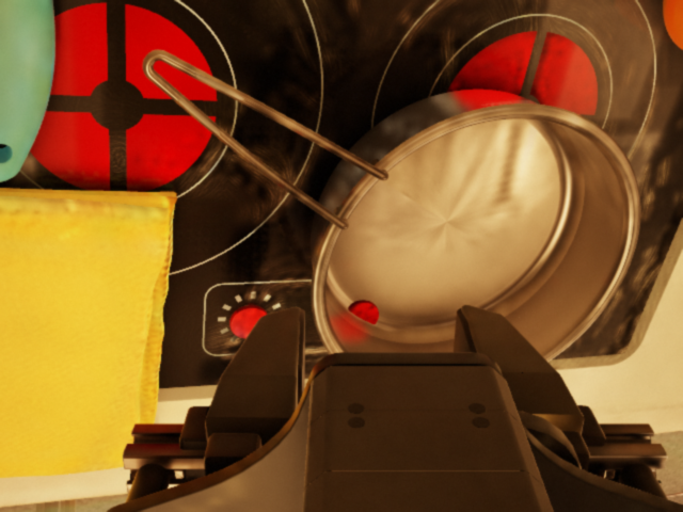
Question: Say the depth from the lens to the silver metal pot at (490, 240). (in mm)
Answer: 246 millimetres

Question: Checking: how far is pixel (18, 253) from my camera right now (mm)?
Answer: 195 millimetres

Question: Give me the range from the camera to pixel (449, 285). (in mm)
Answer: 251 millimetres

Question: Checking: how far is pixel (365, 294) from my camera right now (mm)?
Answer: 244 millimetres

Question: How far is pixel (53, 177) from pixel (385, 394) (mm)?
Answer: 130 millimetres

